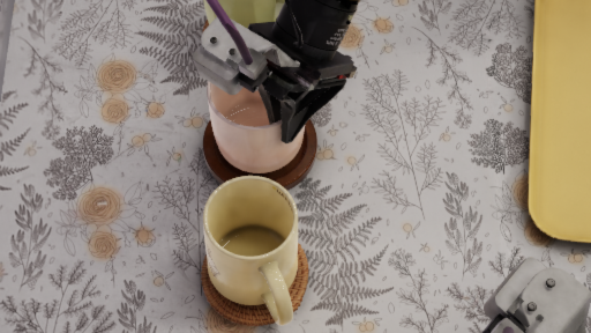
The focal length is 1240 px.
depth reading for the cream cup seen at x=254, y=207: 43.9 inches
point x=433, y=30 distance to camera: 50.4 inches
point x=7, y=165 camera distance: 47.1 inches
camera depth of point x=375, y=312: 44.2 inches
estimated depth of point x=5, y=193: 46.5 inches
